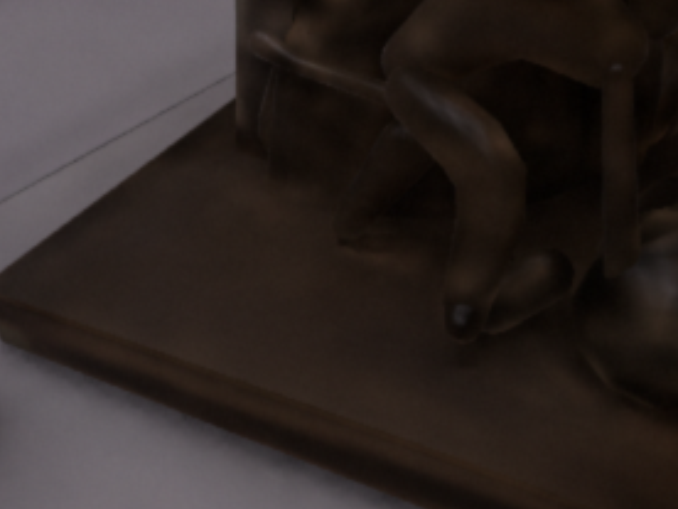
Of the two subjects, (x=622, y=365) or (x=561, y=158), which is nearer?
(x=622, y=365)

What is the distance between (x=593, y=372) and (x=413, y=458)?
0.212 ft

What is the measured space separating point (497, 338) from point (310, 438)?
0.071m

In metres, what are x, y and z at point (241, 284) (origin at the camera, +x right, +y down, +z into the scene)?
(-0.037, 0.011, 0.296)

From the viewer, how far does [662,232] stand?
24.2 centimetres

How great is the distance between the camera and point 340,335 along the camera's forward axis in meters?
0.271

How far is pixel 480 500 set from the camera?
23.2cm

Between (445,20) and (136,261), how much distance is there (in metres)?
0.154

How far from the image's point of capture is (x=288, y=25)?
325mm

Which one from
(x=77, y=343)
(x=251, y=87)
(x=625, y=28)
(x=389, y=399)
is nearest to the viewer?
(x=625, y=28)

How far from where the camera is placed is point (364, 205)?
29.5 cm

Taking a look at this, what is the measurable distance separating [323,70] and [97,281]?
0.120 meters

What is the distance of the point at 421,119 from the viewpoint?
0.808 feet

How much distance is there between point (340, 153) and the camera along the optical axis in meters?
0.327

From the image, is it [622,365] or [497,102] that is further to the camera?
[497,102]

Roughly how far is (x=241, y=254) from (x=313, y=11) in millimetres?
104

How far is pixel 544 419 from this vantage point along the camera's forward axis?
24.0 cm

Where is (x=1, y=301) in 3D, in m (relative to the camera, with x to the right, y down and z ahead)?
(-0.132, 0.018, 0.295)

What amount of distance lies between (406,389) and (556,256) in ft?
0.211

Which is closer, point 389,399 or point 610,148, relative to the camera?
point 610,148

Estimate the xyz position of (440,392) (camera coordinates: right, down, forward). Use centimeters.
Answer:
(3.1, 4.3, 24.9)

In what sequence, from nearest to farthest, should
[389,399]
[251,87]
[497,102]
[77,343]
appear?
[389,399] → [77,343] → [497,102] → [251,87]

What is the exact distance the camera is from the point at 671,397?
23.4 centimetres
